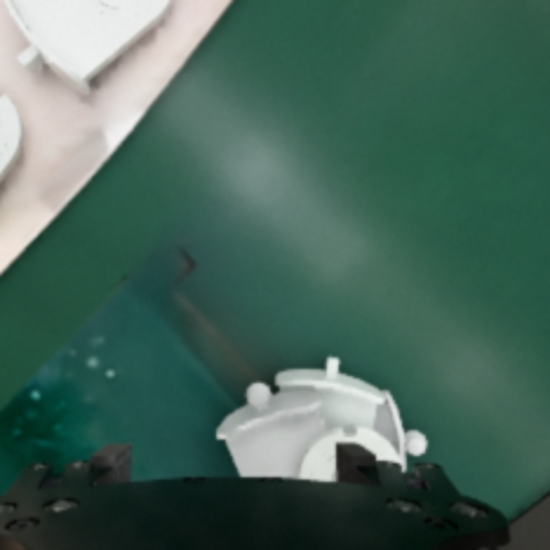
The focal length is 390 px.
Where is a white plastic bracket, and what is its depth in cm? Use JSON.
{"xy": [264, 431], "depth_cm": 20.7}
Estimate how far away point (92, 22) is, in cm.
20.0
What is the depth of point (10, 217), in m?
0.22
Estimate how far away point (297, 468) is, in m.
0.21
